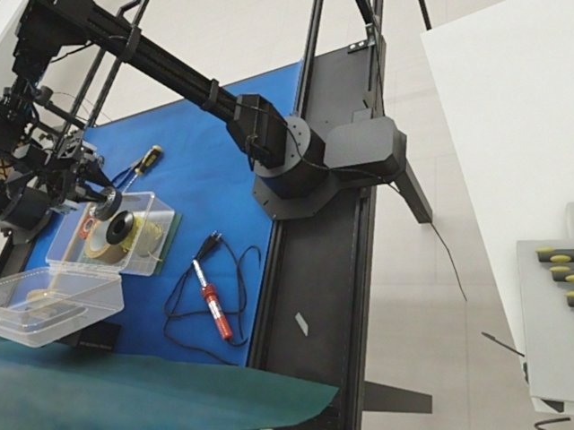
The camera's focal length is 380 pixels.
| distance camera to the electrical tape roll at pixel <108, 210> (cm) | 80 |
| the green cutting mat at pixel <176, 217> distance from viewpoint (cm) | 87 |
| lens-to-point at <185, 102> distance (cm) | 108 |
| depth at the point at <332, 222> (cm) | 65 |
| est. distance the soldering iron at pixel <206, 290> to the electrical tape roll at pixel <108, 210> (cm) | 29 |
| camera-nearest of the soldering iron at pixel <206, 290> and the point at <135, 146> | soldering iron at pixel <206, 290> |
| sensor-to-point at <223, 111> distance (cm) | 55 |
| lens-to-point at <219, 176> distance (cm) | 86 |
